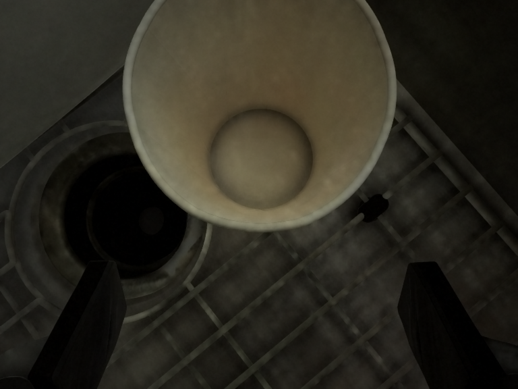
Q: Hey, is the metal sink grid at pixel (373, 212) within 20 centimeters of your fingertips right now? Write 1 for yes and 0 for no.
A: 1
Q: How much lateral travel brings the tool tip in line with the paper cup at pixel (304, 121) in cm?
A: Something like 2.4 centimeters right.
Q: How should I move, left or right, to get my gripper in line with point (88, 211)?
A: For point (88, 211), it's left.
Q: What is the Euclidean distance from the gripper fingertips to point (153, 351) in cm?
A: My estimate: 16.0 centimeters.
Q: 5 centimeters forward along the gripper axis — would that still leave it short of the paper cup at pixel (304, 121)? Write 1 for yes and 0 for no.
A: 1
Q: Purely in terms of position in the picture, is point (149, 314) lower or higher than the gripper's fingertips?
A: In the picture, point (149, 314) appears lower than the gripper's fingertips.
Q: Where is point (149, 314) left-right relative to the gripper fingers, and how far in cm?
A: Estimate: 6.5 centimeters left.
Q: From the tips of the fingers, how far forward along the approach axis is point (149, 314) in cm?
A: Still 5.3 centimeters.
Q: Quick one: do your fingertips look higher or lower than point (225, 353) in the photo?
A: The fingertips are higher in the photo.
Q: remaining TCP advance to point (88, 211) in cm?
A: Roughly 15.0 centimeters.
